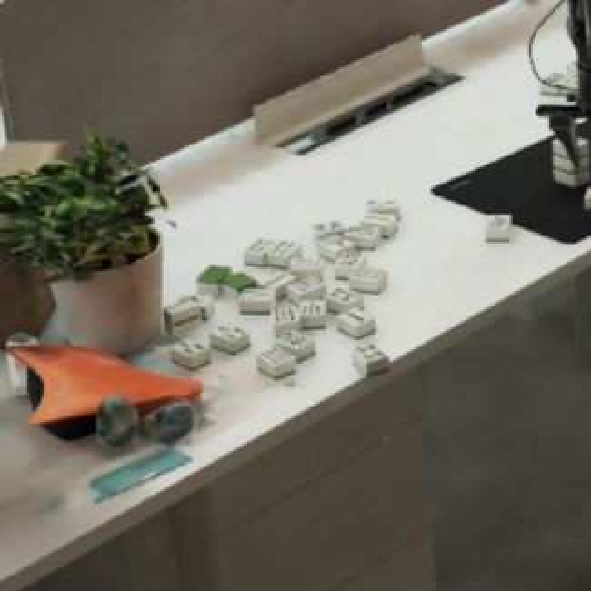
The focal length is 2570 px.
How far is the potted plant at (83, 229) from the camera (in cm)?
325.8
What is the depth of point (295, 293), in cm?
339.1
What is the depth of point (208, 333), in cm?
334.5
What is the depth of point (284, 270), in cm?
350.1
